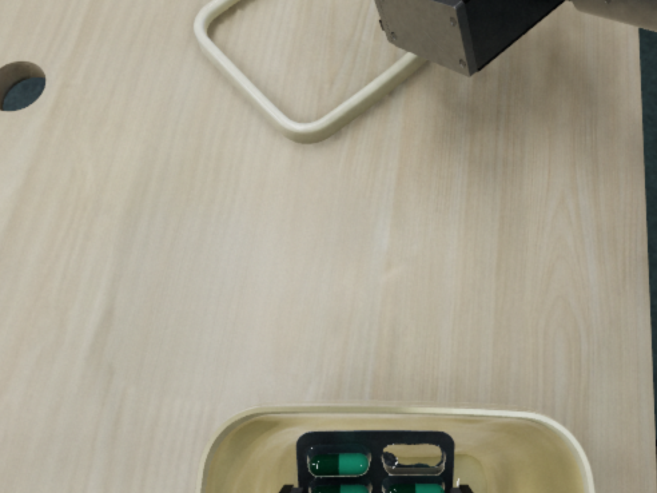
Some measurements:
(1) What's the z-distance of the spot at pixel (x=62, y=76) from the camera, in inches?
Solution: Around 18.4 in
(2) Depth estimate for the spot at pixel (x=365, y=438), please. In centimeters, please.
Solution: Around 18.1 cm
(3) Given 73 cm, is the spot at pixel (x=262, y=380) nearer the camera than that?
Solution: Yes
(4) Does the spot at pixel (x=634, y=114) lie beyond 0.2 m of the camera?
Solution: Yes
